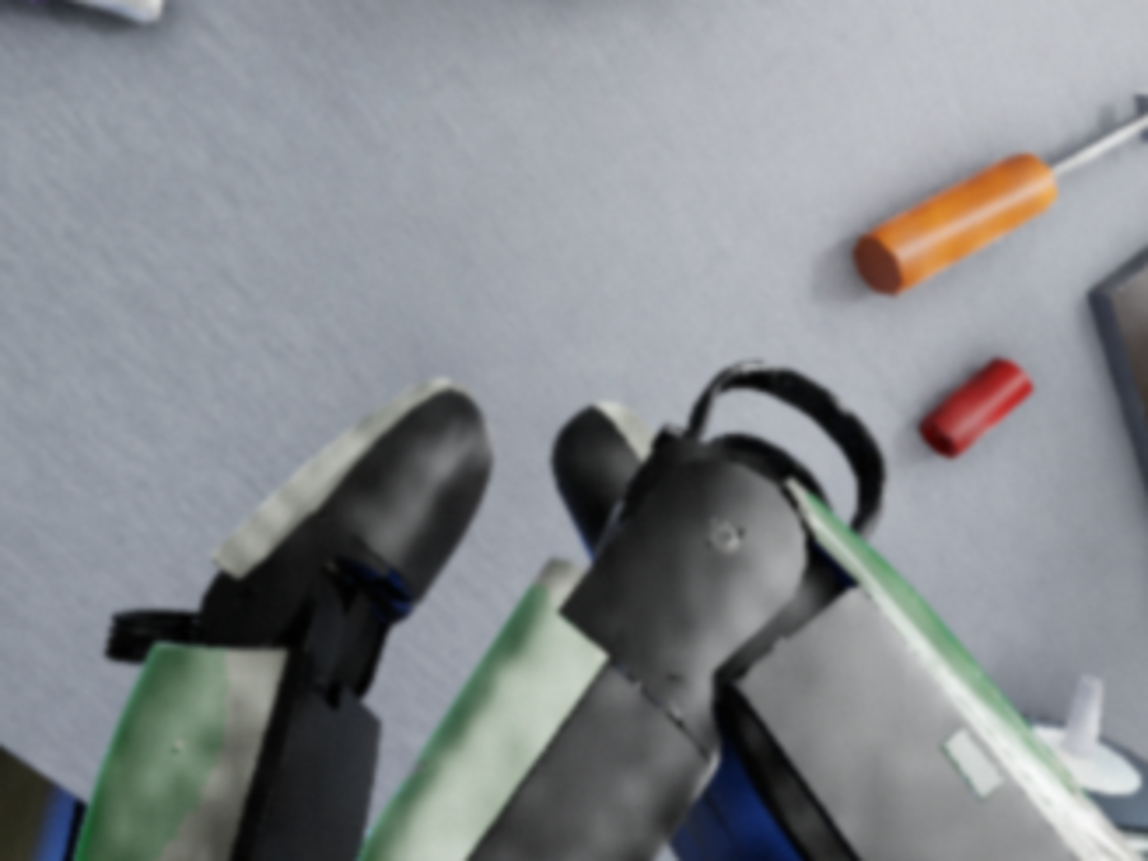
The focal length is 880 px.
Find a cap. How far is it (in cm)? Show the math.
Position in the image: (988, 407)
Edges: (931, 445), (1021, 367)
Span in the image = √((1021 - 931)² + (445 - 367)²) = 119 px
True span ≈ 4.1 cm
Distance from the camera = focal length · true span / span in the image = 880 · 4.1 / 119 = 30.3 cm
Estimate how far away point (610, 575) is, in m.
0.076
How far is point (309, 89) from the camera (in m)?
0.226
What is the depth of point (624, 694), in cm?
7.1
